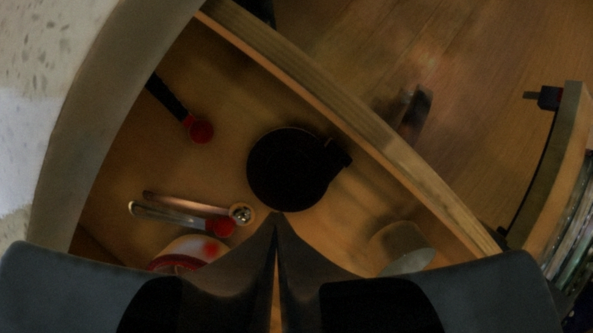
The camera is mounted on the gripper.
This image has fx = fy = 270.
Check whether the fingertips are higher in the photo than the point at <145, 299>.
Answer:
Yes.
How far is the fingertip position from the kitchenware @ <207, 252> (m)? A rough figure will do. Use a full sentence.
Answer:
The straight-line distance between the gripper tips and the kitchenware @ <207, 252> is 0.09 m.
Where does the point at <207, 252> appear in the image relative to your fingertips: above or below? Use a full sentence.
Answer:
In the image, the point at <207, 252> is below the fingertips.
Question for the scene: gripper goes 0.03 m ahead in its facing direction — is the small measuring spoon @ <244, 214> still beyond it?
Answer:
yes
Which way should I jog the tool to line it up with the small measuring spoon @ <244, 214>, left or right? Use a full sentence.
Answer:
To center on the small measuring spoon @ <244, 214>, the arm must translate left.
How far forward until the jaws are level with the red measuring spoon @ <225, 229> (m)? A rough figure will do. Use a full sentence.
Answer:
The remaining forward travel before the fingers are even with the red measuring spoon @ <225, 229> is 0.04 m.
